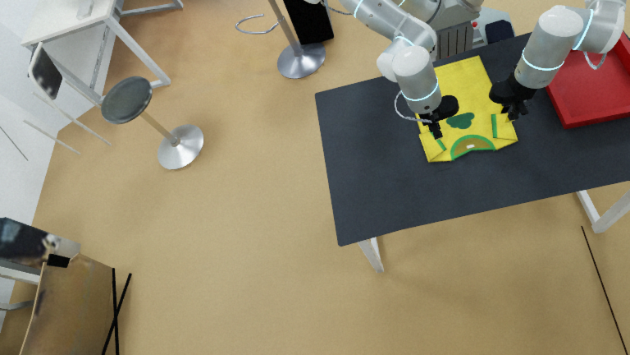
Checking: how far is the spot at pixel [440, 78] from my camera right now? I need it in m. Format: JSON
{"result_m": 1.51}
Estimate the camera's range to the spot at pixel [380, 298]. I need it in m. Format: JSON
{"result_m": 1.92}
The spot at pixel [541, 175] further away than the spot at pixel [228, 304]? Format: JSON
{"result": false}
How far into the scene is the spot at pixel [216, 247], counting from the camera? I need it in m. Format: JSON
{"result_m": 2.33}
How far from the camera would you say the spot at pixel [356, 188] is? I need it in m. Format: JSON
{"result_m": 1.40}
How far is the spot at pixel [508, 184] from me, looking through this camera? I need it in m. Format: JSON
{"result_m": 1.25}
